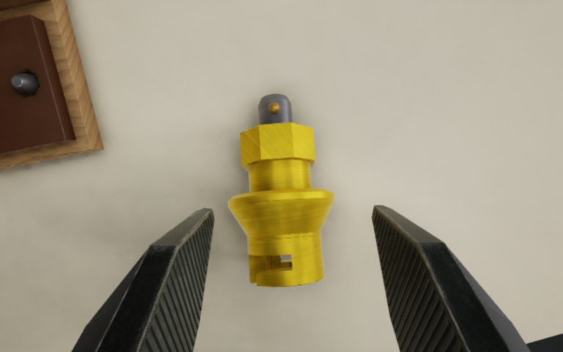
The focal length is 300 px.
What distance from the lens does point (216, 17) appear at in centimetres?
14.0

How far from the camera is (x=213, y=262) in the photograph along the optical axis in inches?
5.98

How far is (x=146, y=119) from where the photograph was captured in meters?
0.14

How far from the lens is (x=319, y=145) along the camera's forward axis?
5.73 inches

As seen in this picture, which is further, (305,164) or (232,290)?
(232,290)

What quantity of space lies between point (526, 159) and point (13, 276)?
0.26 metres

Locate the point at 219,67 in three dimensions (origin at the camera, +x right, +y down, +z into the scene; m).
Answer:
(-0.029, -0.051, 0.142)

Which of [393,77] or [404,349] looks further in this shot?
[393,77]

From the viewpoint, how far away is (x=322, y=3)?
139mm

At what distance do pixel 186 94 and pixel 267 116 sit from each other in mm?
46

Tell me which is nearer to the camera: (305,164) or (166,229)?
(305,164)

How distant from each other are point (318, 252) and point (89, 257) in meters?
0.12

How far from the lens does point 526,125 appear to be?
0.14 m

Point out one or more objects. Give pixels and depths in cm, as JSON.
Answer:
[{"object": "yellow stepped cylinder", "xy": [273, 200], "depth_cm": 10.4}]

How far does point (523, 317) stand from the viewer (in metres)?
0.15

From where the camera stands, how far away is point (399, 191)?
14.8 cm

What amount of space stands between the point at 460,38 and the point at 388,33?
3.3 cm

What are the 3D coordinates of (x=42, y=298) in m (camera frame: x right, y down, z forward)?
(-0.122, 0.063, 0.154)
